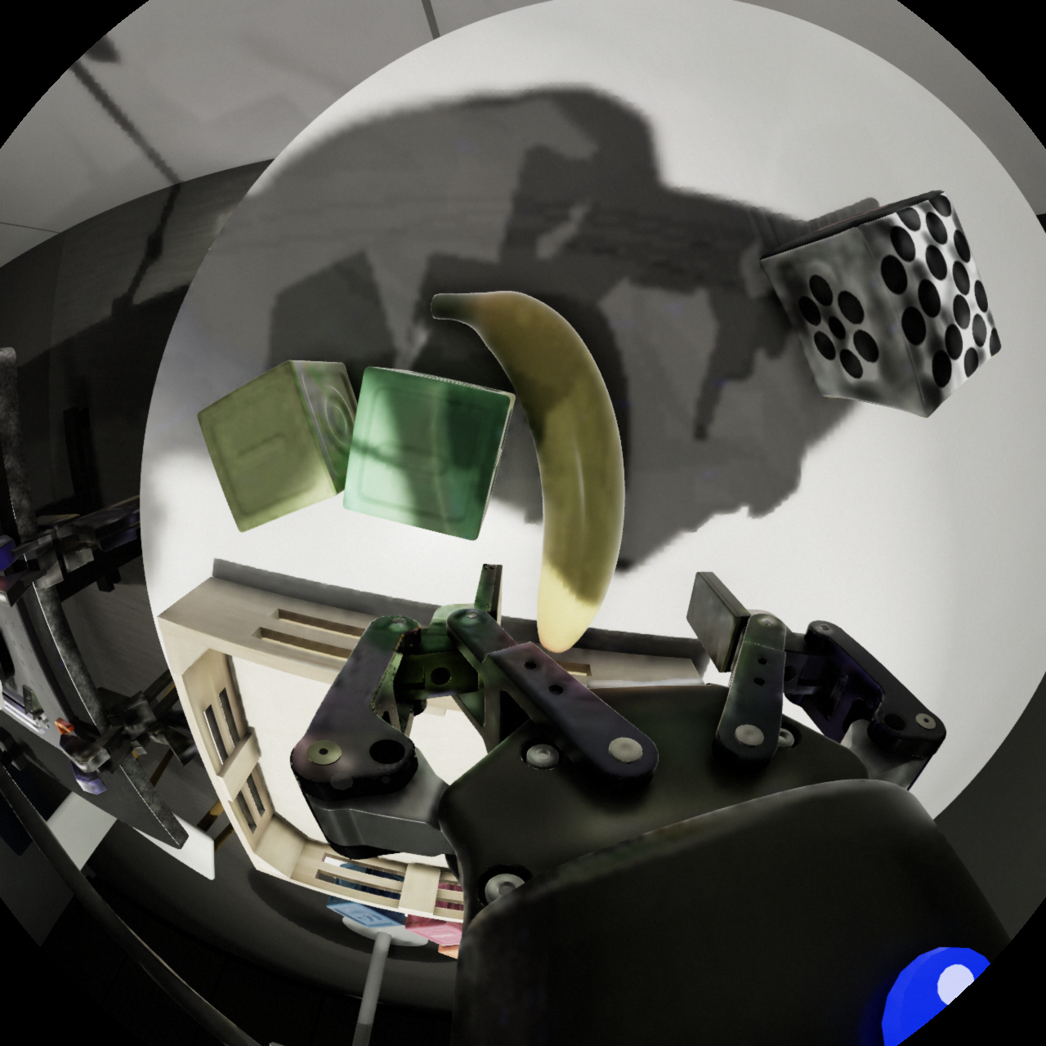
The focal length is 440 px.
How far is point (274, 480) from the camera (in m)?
0.15
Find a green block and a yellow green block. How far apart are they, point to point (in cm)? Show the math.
Green block: at (419, 471), depth ≈ 15.3 cm
Yellow green block: at (293, 436), depth ≈ 15.0 cm
Gap across the image ≈ 5.2 cm
Depth gap = 15.3 − 15.0 = 0.3 cm
Straight-line distance = √(gap across the image² + depth gap²) = √(5.2² + 0.3²) = 5.2 cm
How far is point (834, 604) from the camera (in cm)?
22.8
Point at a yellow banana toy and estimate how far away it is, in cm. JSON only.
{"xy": [569, 377], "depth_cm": 15.9}
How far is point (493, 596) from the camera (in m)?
0.13
